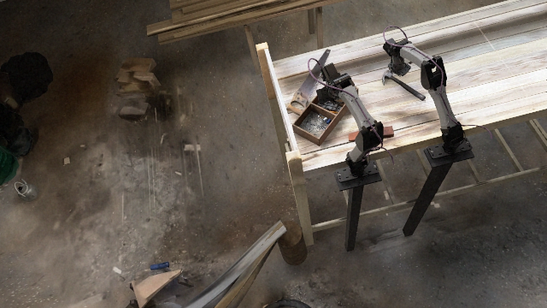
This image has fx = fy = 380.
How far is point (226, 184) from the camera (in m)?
3.331
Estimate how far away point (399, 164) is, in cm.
317.8
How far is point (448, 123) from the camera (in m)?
1.727
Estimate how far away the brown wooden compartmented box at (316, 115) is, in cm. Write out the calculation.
Real size ≈ 18.4 cm
Opposite edges: (306, 107), (333, 129)
Size in pixels = √((333 − 306)² + (129 − 107)²) = 35 px
Depth = focal length × real size / size in pixels = 380 × 18.4 / 35 = 199.8 cm
